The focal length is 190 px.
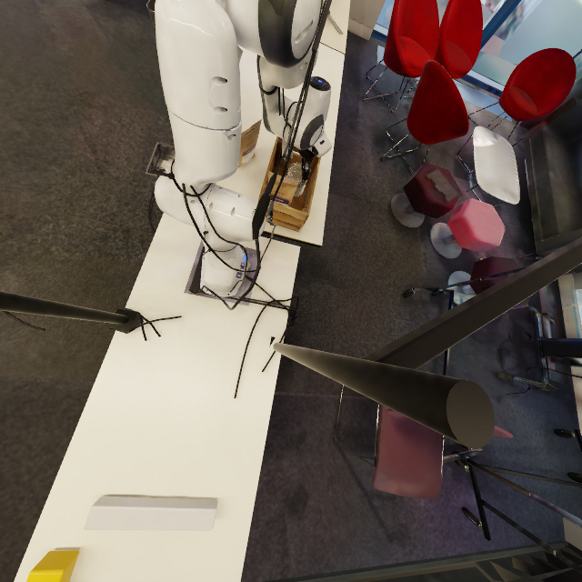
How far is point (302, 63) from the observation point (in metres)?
0.366

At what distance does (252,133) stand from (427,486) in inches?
79.93

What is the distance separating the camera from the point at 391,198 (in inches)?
84.49

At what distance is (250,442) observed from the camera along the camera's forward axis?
0.675 meters

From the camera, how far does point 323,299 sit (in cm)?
168.2

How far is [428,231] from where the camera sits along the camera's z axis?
85.20 inches

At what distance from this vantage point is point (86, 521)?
0.519 m

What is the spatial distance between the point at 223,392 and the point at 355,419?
1291 mm

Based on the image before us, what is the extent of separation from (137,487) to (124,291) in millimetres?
1203

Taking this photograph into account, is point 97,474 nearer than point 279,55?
No

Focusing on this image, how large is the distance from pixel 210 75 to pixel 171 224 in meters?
0.678

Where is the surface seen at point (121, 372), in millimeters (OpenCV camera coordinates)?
(-569, 273, 642)

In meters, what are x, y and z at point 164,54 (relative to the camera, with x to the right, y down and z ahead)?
(-0.154, -0.287, 0.232)

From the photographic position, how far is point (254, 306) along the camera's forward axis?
0.787 metres

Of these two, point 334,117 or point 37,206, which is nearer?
point 334,117

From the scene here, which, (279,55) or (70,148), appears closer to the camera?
(279,55)

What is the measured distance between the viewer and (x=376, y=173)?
2.184 metres

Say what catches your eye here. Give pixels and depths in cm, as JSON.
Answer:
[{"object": "dark maroon stool", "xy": [422, 198], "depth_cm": 175.3}, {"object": "tub chair", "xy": [435, 121], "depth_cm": 175.6}, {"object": "mauve chair", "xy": [414, 461], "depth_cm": 109.9}, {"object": "pink stool", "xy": [472, 222], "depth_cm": 177.6}]
